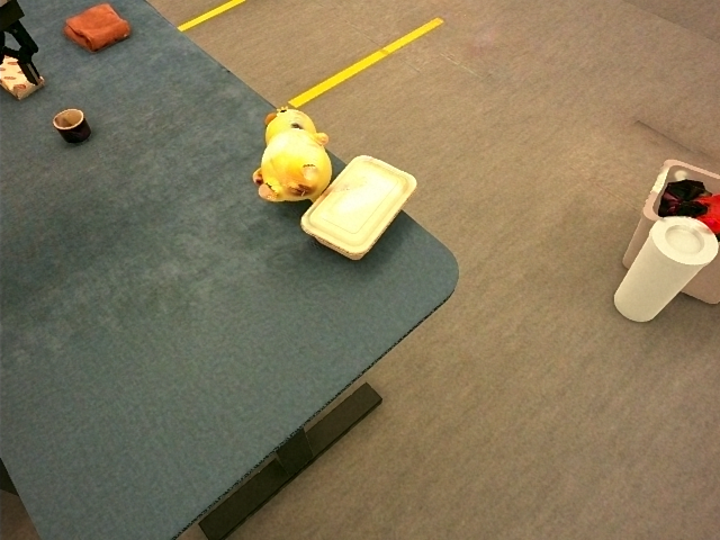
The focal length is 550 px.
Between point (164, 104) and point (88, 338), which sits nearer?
point (88, 338)

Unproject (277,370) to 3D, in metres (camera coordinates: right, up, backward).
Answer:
(-0.123, -0.150, -0.822)

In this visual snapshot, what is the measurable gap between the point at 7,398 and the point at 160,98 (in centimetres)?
67.1

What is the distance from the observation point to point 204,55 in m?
1.255

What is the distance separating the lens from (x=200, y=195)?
1.021 metres

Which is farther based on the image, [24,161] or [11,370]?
[24,161]

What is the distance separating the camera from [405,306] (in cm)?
87.6

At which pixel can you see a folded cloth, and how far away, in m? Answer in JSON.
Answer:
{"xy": [101, 27], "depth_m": 1.295}

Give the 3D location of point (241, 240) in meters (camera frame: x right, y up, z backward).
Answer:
(-0.206, 0.052, -0.960)

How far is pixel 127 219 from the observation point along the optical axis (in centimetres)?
99.3

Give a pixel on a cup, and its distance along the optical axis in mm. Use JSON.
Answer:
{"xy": [74, 123], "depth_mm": 1126}

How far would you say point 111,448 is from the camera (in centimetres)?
76.6

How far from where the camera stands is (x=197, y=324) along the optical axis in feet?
2.854

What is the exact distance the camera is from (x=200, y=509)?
0.721 m

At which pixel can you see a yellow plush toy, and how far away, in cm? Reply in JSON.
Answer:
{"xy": [308, 164], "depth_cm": 90.5}

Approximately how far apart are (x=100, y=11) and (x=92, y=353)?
92.9 cm

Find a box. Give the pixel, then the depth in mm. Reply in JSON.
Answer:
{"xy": [359, 205], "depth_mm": 912}

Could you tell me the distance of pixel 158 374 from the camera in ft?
2.708

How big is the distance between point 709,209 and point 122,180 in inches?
59.36

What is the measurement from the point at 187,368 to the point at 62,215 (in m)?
0.414

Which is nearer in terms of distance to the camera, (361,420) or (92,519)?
(92,519)
